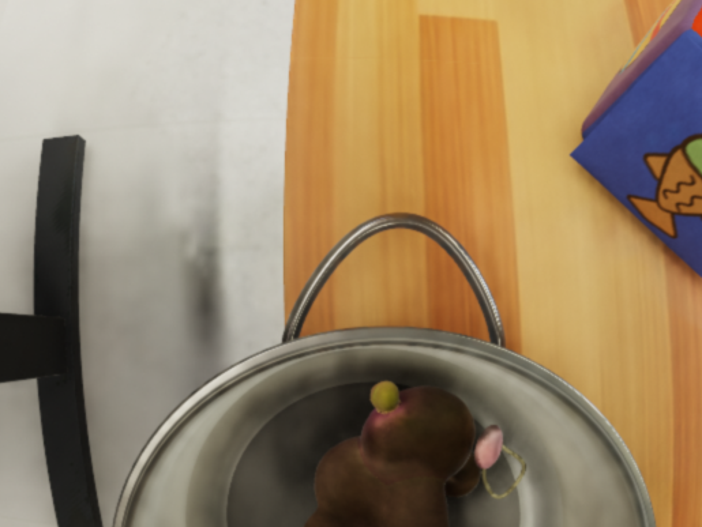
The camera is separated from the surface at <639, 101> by 132 millimeters.
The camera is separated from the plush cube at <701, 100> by 115 millimeters.
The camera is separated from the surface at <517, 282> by 173 millimeters.
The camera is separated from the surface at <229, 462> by 162 millimeters.
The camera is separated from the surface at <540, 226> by 176 millimeters.
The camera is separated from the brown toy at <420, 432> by 135 millimeters.
